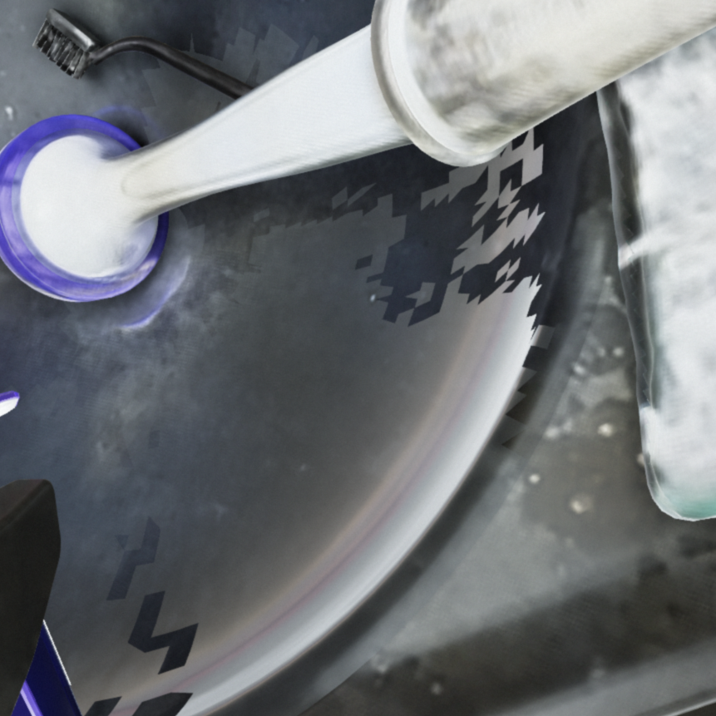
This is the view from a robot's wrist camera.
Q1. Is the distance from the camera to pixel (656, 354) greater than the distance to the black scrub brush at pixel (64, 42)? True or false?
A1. False

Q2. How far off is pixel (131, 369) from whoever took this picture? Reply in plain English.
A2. Pixel (131, 369) has a depth from the camera of 44.7 cm.

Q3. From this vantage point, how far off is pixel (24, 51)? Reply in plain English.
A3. The distance from the camera to pixel (24, 51) is 45.9 cm.

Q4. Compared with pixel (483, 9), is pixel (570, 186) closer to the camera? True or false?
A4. False

